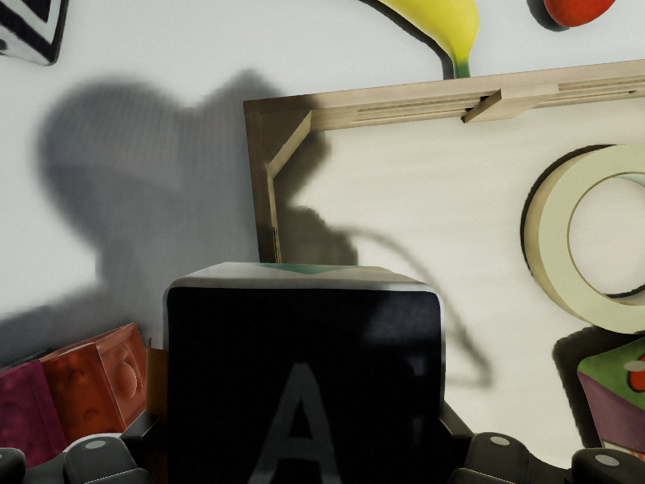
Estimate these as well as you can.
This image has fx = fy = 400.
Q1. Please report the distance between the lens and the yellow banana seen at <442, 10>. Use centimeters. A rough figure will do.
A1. 23 centimeters

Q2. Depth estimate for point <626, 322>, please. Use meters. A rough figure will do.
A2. 0.25 meters

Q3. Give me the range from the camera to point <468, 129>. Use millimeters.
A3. 262 millimeters

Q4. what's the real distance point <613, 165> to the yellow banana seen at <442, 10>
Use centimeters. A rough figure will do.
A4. 14 centimeters

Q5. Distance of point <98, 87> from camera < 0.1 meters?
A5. No

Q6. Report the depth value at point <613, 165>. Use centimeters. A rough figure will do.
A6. 25 centimeters

